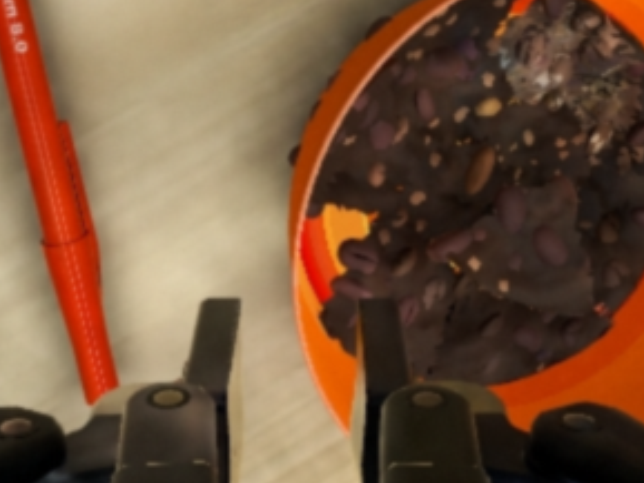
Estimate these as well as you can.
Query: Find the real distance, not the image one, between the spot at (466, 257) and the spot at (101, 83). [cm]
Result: 8.5 centimetres
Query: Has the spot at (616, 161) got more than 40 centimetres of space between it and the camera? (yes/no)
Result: No
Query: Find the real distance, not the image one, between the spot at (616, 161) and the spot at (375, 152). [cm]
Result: 6.1 centimetres
